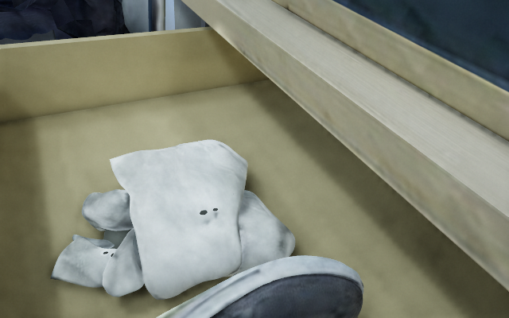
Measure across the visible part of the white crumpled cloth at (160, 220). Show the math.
Actual span ≈ 17.4 cm
Edges: (58, 256), (249, 190)
Span in the image = √((249 - 58)² + (256 - 190)²) = 202 px
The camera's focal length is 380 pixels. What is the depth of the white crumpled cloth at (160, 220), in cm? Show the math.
Distance from the camera = focal length · actual span / span in the image = 380 · 17.4 / 202 = 32.7 cm
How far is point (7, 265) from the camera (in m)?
0.331
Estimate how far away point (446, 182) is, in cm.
22.4
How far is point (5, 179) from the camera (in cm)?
41.4
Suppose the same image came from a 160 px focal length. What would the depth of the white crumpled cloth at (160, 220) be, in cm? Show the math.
Distance from the camera = focal length · actual span / span in the image = 160 · 17.4 / 202 = 13.8 cm
